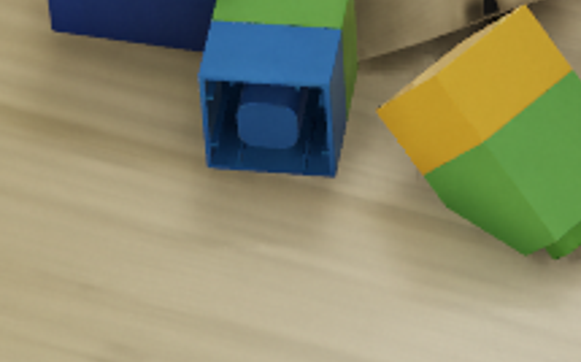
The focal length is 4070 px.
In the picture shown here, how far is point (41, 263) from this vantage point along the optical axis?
0.97 metres

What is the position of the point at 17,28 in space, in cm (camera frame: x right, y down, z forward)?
(-6.9, -3.9, 102.9)

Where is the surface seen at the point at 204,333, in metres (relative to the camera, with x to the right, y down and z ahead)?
(-0.020, 0.036, 0.951)

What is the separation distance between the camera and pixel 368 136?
3.263 feet

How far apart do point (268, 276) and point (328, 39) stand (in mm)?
59

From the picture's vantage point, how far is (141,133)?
1.00m

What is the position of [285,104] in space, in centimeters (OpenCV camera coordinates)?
(-0.1, -1.8, 97.0)

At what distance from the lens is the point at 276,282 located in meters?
0.96

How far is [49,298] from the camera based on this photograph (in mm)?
962

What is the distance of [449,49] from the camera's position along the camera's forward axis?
1.01 metres

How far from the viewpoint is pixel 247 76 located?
965 millimetres

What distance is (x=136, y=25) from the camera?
1.02 meters

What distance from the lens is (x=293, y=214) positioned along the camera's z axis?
38.47 inches
